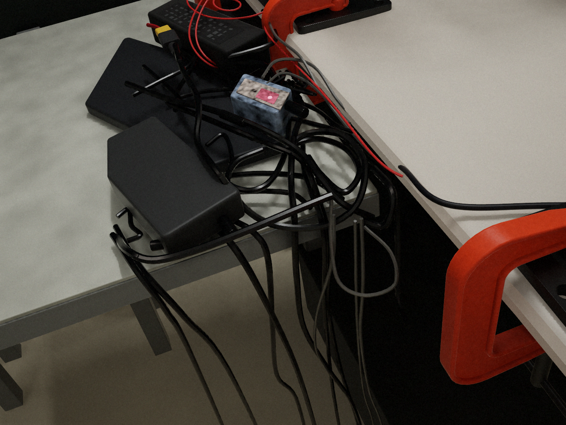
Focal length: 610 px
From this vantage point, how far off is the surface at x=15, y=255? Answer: approximately 50.4 centimetres
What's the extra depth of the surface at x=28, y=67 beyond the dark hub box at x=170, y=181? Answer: approximately 26.3 centimetres
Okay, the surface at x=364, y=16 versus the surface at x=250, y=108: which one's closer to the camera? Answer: the surface at x=250, y=108
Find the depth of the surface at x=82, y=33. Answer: approximately 79.0 centimetres
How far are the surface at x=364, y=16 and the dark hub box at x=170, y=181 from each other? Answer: approximately 29.3 centimetres
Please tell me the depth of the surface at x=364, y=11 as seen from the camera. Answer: approximately 62.9 centimetres
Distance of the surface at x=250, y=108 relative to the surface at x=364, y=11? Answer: approximately 18.3 centimetres
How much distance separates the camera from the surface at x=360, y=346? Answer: approximately 60.8 centimetres
